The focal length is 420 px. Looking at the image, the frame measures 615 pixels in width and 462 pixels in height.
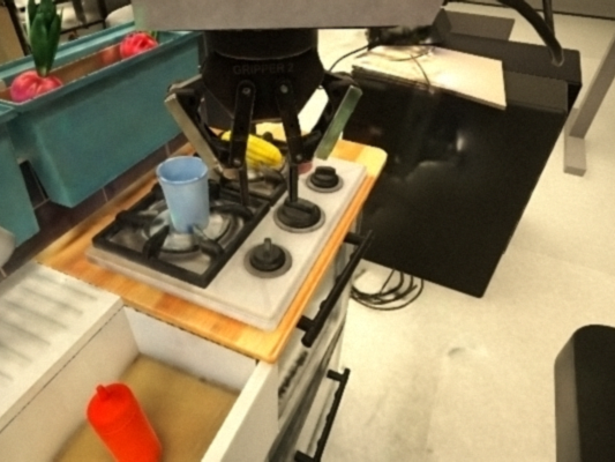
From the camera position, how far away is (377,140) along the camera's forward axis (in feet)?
3.392

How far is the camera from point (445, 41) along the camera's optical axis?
121.1 cm

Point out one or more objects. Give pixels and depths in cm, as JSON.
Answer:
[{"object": "red bottle", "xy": [112, 418], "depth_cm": 29.8}, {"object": "light blue cup", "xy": [187, 203], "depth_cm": 40.7}, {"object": "stove knob", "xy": [264, 252], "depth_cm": 40.0}, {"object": "toy radish", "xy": [34, 83], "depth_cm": 36.6}]

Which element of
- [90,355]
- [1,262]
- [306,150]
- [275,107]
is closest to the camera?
[1,262]

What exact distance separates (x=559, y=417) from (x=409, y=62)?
0.943 m

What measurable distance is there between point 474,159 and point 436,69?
0.224 metres

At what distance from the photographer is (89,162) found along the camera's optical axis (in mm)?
416

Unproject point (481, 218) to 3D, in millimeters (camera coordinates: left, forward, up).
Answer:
(-424, 1036, 29)

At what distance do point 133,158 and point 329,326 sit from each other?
44.2 centimetres

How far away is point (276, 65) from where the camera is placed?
27.9 centimetres

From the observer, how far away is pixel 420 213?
3.610ft

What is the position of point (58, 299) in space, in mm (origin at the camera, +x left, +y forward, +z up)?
(236, 389, -65)

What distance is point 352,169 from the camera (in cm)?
56.3

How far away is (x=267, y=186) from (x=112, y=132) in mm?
184

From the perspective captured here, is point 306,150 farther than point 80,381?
No

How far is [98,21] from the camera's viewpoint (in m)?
1.718

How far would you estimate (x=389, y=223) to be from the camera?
116.2 centimetres

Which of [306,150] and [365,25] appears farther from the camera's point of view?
[306,150]
